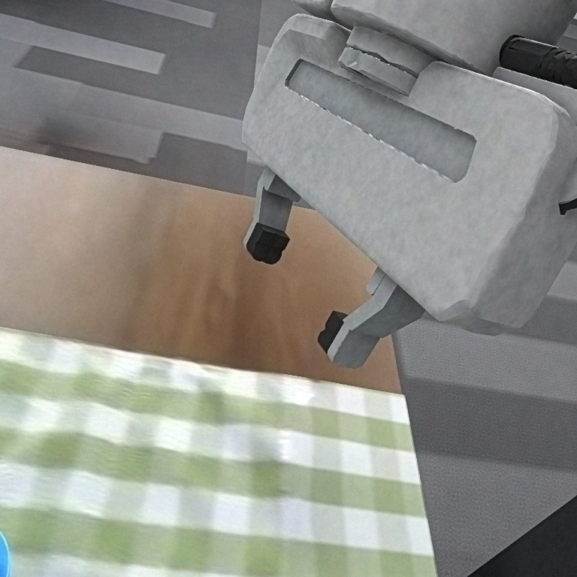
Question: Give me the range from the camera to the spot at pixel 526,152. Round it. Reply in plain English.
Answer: It's 16cm away.

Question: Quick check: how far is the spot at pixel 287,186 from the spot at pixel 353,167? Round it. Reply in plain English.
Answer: About 8cm apart.

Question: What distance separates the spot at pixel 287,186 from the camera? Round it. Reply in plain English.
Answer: Roughly 30cm from the viewpoint.

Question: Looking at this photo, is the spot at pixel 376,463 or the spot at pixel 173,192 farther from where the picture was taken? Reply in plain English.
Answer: The spot at pixel 173,192, I'd say.

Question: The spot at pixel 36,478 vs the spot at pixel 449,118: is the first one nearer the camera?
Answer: no

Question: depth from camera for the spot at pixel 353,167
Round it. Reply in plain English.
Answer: Around 23cm.

